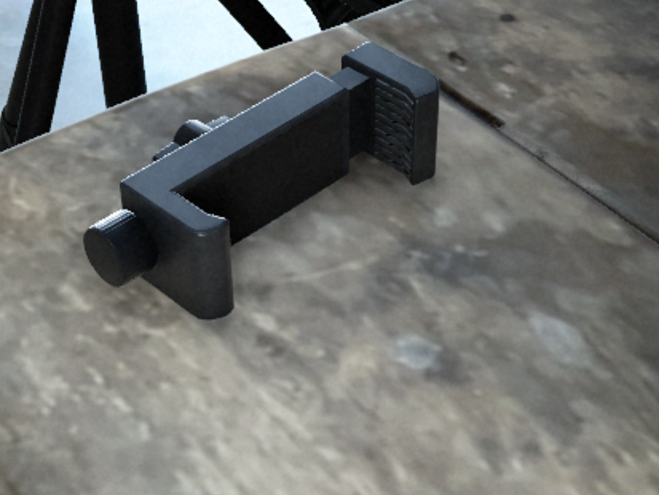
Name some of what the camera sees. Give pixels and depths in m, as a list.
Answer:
- black phone clamp (233, 162): 0.385 m

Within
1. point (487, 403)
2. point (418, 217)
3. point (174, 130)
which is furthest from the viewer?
point (174, 130)

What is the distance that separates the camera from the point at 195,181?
1.236 feet

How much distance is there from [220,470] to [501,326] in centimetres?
8.5

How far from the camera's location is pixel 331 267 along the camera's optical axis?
395mm

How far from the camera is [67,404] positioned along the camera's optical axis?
356 mm

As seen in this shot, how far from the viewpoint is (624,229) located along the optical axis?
41.3cm

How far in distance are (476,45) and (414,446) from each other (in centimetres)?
18.1

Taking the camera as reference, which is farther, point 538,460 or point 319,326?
point 319,326

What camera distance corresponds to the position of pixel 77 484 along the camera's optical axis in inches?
13.29

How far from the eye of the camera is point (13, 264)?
394 mm

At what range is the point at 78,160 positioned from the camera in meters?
0.429

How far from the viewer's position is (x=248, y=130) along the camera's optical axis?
39.2 centimetres

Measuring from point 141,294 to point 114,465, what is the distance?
5.8 cm

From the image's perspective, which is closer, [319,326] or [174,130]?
[319,326]

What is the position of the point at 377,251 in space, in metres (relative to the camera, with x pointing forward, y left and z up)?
(0.401, -0.013, -0.001)

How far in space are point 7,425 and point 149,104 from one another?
135 mm

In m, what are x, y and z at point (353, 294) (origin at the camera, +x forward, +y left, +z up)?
(0.387, -0.006, -0.012)
